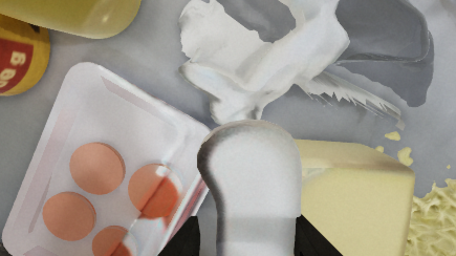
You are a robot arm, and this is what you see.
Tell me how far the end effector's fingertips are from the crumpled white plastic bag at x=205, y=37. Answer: Around 0.148 metres to the crumpled white plastic bag at x=205, y=37.
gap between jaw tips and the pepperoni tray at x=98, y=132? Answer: I estimate 0.162 metres.
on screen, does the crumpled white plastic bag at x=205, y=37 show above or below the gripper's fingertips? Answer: In the picture, the crumpled white plastic bag at x=205, y=37 is above the gripper's fingertips.
